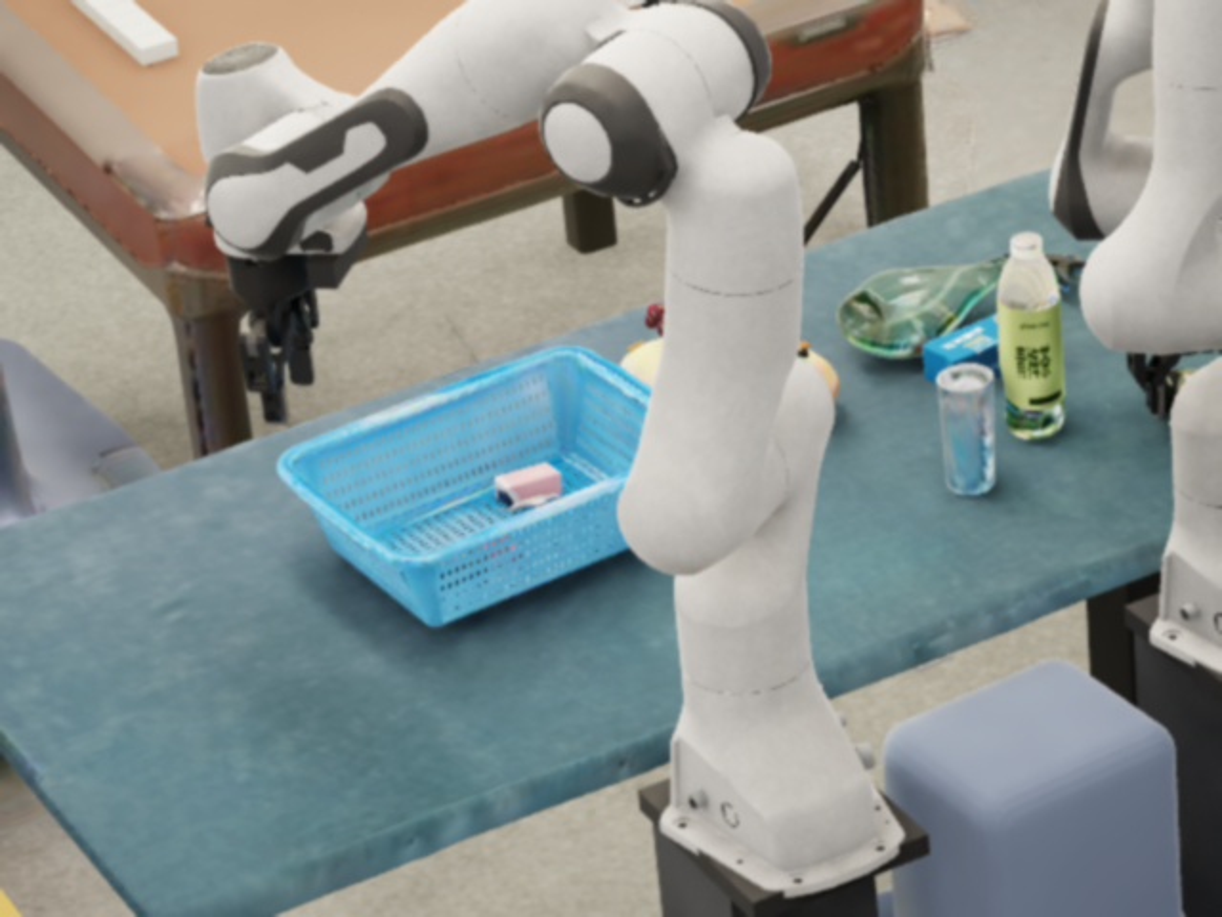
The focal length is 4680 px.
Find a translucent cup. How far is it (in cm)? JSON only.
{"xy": [967, 413], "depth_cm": 439.2}
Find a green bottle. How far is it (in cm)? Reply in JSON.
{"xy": [1028, 348], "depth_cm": 446.6}
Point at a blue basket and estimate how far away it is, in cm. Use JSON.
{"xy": [569, 363], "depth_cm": 454.5}
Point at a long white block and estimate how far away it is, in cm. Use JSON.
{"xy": [111, 12], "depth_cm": 553.4}
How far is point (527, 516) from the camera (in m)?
4.28
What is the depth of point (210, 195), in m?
3.92
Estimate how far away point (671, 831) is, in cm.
397.4
